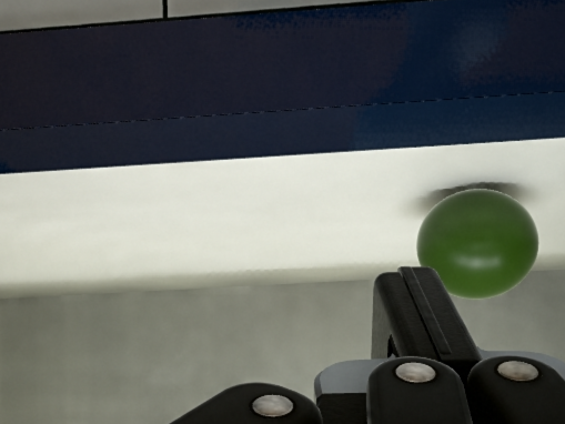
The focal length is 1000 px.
Operator: Where along the depth axis is pixel x=38, y=224, counting from the camera?
Robot: Approximately 56.6 centimeters
Operator: How long would a straight line from the green fruit seen at x=500, y=245 to pixel x=304, y=4 be?
Robot: Approximately 41.1 centimeters
Operator: What's the camera's distance to the green fruit seen at x=500, y=245?
Robot: Approximately 50.8 centimeters
